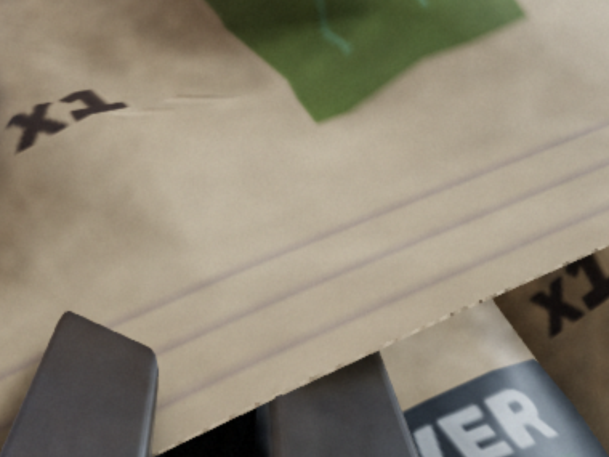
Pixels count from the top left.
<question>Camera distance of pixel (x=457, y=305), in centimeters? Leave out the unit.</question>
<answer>4.0</answer>
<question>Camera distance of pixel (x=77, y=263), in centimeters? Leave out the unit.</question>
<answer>4.4</answer>
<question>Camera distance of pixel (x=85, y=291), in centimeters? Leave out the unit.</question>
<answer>4.3</answer>
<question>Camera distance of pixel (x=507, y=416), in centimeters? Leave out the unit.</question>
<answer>9.2</answer>
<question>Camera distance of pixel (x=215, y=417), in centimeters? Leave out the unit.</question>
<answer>3.6</answer>
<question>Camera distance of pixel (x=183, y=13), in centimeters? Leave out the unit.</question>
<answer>6.3</answer>
